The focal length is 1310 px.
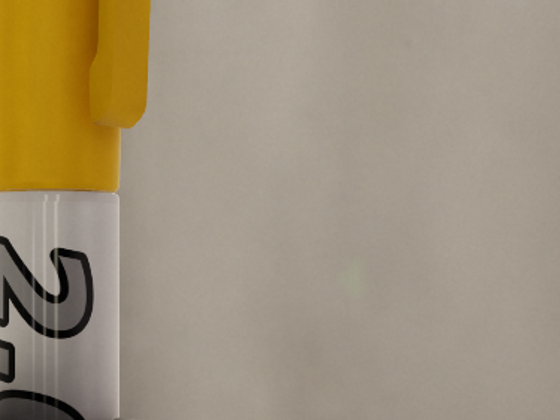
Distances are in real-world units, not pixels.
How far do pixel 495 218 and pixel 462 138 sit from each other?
0.46 inches

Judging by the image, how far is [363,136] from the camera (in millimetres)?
174

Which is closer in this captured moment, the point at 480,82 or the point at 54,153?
the point at 54,153

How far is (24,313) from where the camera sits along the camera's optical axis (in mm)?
97

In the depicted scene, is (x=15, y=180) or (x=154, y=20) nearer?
(x=15, y=180)

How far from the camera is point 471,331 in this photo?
0.175m

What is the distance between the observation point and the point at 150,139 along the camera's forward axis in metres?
0.165

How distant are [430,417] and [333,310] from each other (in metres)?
0.019

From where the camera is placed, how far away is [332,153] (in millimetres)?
172

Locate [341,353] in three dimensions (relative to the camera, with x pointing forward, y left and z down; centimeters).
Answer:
(16.9, -0.8, 1.8)

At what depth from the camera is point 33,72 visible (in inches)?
3.82

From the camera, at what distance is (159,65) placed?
0.547 ft

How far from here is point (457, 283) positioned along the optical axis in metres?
0.175

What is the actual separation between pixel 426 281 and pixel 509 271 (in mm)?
12

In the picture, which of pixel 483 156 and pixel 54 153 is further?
pixel 483 156

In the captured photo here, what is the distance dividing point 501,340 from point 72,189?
92mm

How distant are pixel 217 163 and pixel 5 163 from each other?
0.071 metres

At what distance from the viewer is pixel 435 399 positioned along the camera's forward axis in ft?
0.566

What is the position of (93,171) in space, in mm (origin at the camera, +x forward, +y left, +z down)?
(98, 14, -3)

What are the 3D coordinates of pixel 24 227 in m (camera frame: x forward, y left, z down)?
(0.097, 0.019, 0.001)
